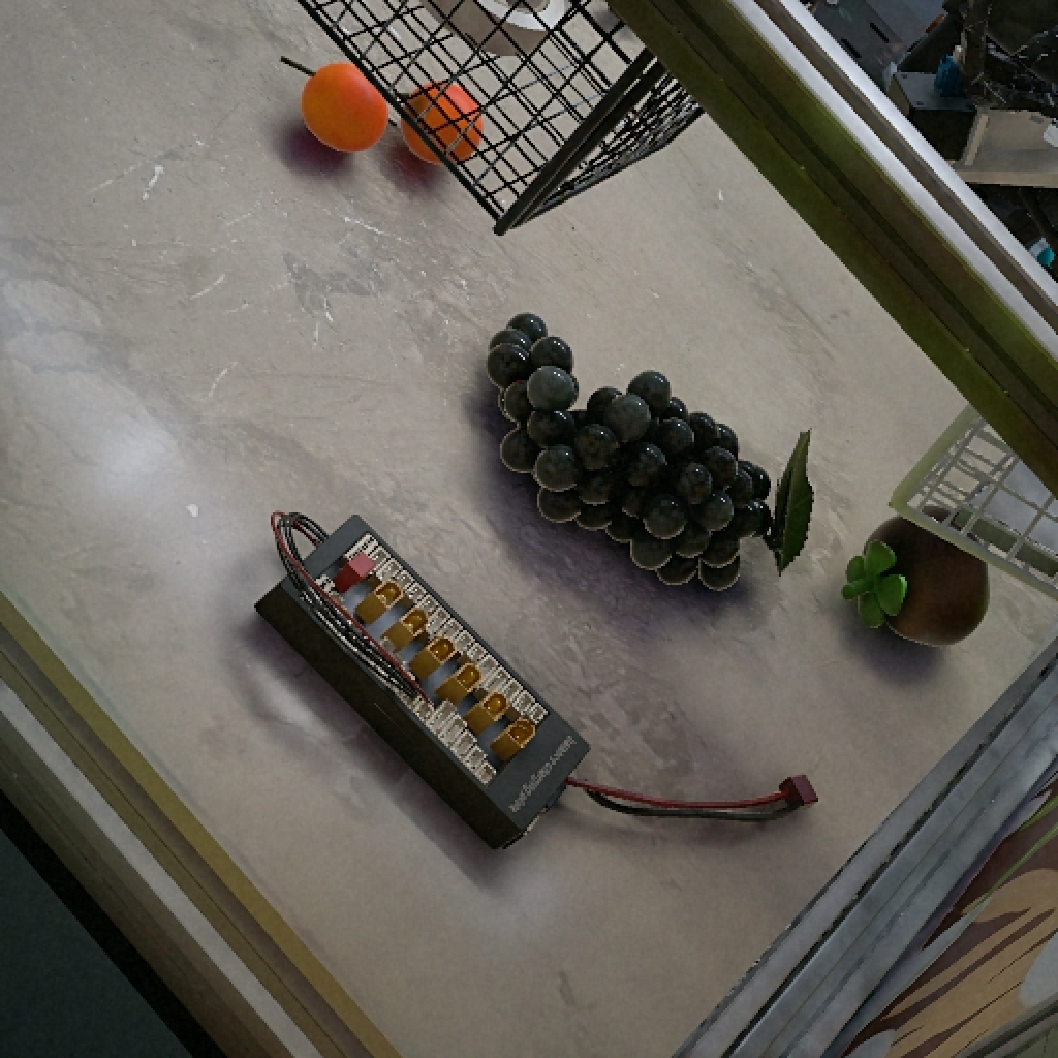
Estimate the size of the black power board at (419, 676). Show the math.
Real size ≈ 15.4 cm
Edges: (272, 529), (551, 807)
Size in the image = √((551 − 272)² + (807 − 529)²) = 394 px
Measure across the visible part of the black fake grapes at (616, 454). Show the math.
Real size ≈ 15.4 cm
Edges: (498, 406), (807, 534)
Size in the image = √((807 − 498)² + (534 − 406)²) = 334 px
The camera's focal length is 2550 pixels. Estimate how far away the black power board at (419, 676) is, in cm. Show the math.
Depth = focal length × real size ÷ size in the image = 2550 × 15.4 ÷ 394 = 99.7 cm
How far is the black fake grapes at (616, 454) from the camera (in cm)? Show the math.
Depth = focal length × real size ÷ size in the image = 2550 × 15.4 ÷ 334 = 117.6 cm
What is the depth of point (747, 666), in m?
1.15
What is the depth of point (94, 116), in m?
1.10
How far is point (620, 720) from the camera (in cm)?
107.9
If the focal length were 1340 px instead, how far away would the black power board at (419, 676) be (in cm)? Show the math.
Depth = focal length × real size ÷ size in the image = 1340 × 15.4 ÷ 394 = 52.4 cm
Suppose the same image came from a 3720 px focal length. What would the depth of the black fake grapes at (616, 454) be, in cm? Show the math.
Depth = focal length × real size ÷ size in the image = 3720 × 15.4 ÷ 334 = 171.5 cm
